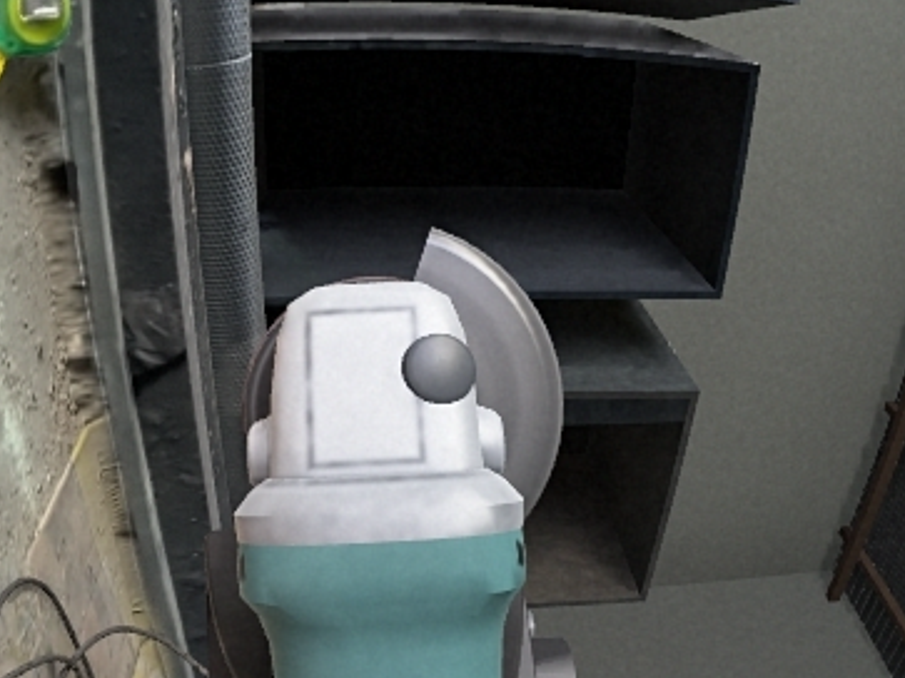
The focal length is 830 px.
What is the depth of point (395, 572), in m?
0.170
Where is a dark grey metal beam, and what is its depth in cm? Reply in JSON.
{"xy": [90, 213], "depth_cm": 56.1}
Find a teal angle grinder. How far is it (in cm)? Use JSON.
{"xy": [347, 519], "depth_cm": 17.1}
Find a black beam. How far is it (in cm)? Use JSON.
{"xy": [148, 267], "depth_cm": 60.7}
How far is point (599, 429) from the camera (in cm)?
183.1
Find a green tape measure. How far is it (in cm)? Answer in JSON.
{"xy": [26, 8], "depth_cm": 42.1}
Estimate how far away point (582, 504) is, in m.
1.780
